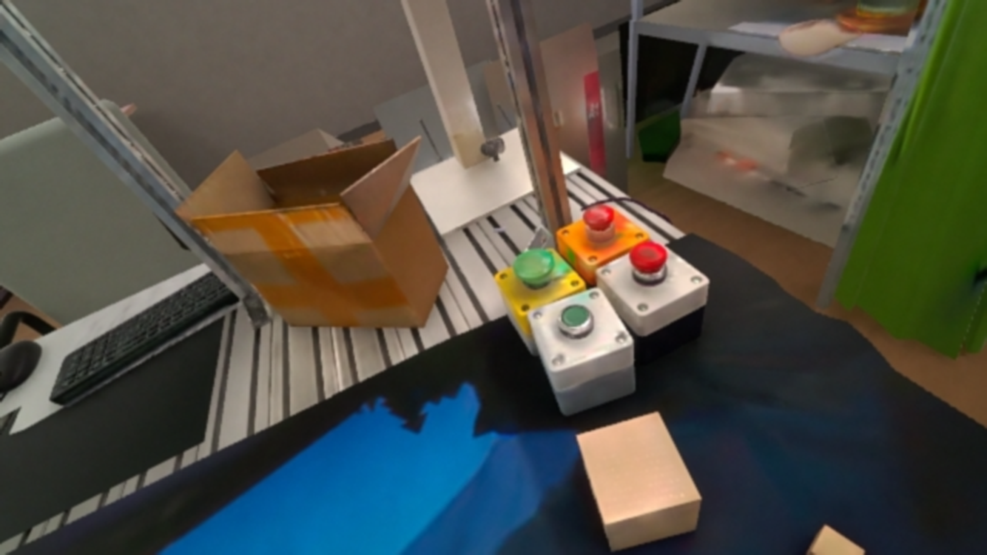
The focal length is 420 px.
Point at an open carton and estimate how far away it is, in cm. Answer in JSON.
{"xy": [313, 218], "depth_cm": 39.5}
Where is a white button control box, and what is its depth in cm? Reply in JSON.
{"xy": [580, 322], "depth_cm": 33.2}
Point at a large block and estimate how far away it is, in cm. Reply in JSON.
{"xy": [642, 497], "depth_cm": 25.6}
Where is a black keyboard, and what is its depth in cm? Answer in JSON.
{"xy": [77, 373], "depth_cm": 56.6}
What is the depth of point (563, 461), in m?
0.34
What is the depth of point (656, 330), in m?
0.35
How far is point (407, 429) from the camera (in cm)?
40.0
